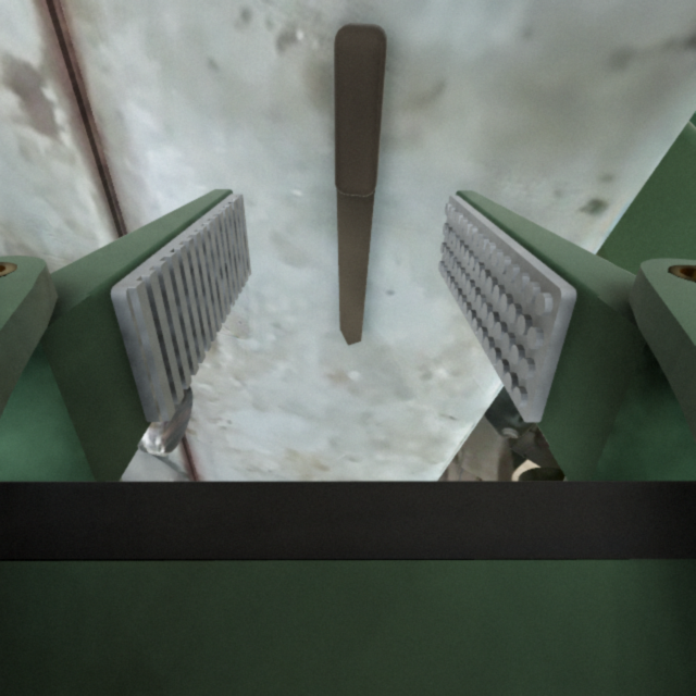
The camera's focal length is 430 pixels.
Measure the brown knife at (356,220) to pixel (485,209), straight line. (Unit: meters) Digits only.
0.067

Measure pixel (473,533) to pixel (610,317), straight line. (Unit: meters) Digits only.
0.036

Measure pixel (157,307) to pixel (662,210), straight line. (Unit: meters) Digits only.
0.563

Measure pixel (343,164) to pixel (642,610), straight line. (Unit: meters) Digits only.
0.134

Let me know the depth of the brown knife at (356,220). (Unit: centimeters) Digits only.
15.2

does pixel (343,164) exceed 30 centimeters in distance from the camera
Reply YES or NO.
NO

